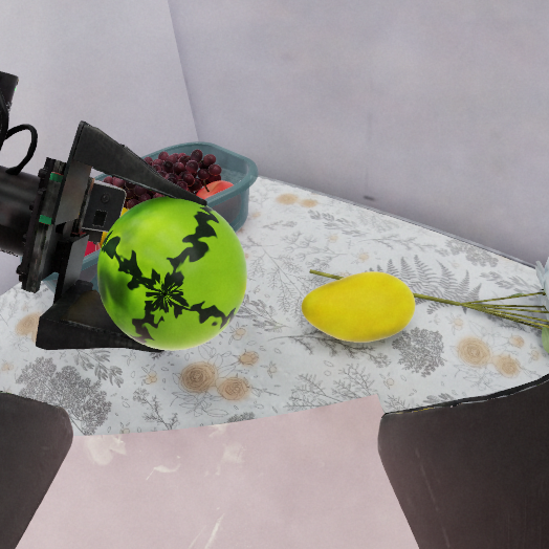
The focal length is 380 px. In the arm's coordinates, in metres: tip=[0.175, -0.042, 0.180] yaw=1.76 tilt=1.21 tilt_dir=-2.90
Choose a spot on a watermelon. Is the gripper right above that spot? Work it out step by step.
Watermelon: pixel (173, 302)
Going straight down, the gripper lands at: (279, 540)
Gap right in the picture ≈ -0.030 m
Gap up in the picture ≈ 0.072 m
Picture right, in the arm's axes = (cos(yaw), sin(yaw)) = (cos(1.76), sin(1.76)) = (-0.188, 0.982)
Picture up, in the arm's axes = (-sin(yaw), cos(yaw)) = (-0.982, -0.188)
Move = gap right · picture right + gap up · picture up = -0.030 · (-0.188, 0.982) + 0.072 · (-0.982, -0.188) = (-0.065, -0.043) m
New position = tip + move = (0.175, -0.042) + (-0.065, -0.043) = (0.110, -0.085) m
Distance to move = √((-0.065)² + (-0.043)²) = 0.078 m
Lined up (within 0.02 m)? 0.078 ≥ 0.02, so no
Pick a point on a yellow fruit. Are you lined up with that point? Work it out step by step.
Yellow fruit: pixel (337, 310)
Going straight down, the gripper lands at: (279, 540)
Gap right in the picture ≈ 0.069 m
Gap up in the picture ≈ 0.184 m
Picture right, in the arm's axes = (cos(yaw), sin(yaw)) = (cos(1.76), sin(1.76)) = (-0.188, 0.982)
Picture up, in the arm's axes = (-sin(yaw), cos(yaw)) = (-0.982, -0.188)
Move = gap right · picture right + gap up · picture up = 0.069 · (-0.188, 0.982) + 0.184 · (-0.982, -0.188) = (-0.194, 0.033) m
New position = tip + move = (0.175, -0.042) + (-0.194, 0.033) = (-0.019, -0.009) m
Distance to move = √((-0.194)² + 0.033²) = 0.197 m
Lined up (within 0.02 m)? 0.197 ≥ 0.02, so no
